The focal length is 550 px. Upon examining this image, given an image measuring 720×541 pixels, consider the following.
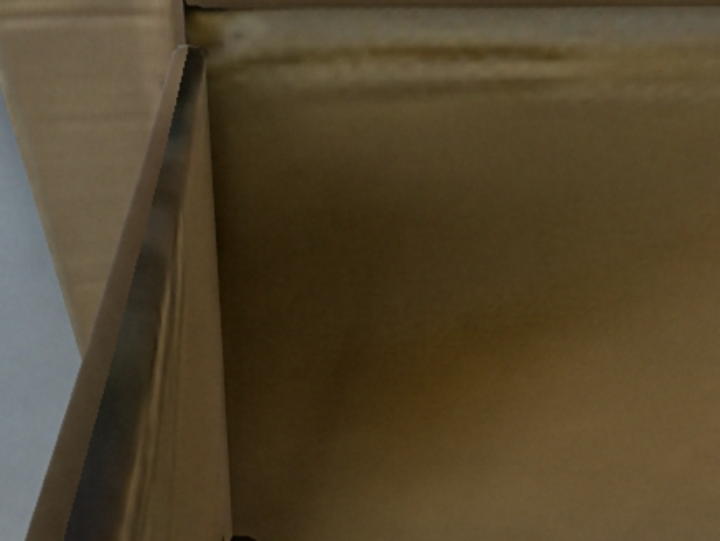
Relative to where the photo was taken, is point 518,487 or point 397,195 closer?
point 397,195

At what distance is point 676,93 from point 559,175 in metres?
0.014

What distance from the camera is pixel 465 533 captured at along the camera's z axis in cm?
15.0

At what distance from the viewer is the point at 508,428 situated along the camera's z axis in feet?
0.384

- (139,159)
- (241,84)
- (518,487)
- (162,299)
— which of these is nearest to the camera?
(162,299)

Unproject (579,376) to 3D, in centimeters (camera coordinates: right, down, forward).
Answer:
(3.9, 2.0, 10.9)

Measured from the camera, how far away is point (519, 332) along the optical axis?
0.097m

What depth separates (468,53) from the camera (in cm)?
6.3

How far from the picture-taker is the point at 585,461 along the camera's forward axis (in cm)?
13.3

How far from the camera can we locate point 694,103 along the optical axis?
7.4 cm

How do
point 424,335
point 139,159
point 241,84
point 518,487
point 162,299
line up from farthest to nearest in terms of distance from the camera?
point 139,159, point 518,487, point 424,335, point 241,84, point 162,299

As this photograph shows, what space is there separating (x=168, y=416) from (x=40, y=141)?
173 millimetres

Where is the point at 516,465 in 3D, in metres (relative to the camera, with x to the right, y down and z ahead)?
(0.033, 0.044, 0.129)

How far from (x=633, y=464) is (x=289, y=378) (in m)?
0.091

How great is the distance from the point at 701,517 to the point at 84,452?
0.631ft

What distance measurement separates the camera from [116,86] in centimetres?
16.4

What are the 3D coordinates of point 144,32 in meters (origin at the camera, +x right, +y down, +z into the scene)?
(-0.064, -0.071, 0.156)

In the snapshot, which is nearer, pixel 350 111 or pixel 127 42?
pixel 350 111

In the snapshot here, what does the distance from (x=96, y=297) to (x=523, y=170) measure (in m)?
0.194

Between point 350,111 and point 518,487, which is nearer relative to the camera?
point 350,111

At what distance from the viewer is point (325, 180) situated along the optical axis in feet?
0.224

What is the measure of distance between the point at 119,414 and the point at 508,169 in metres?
0.062

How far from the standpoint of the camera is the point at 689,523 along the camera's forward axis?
173mm
